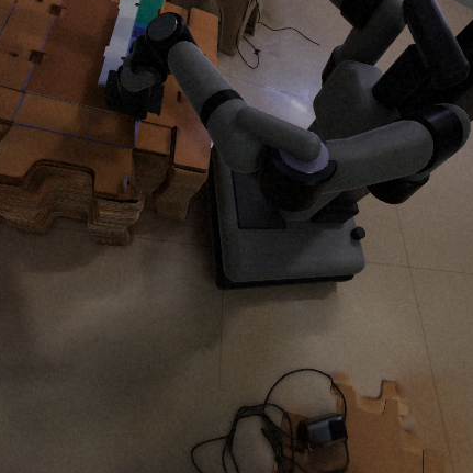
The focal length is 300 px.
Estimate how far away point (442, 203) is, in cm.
152.8
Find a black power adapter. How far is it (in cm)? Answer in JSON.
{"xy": [333, 431], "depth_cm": 87.4}
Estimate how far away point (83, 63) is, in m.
0.749
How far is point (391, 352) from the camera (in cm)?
109.6
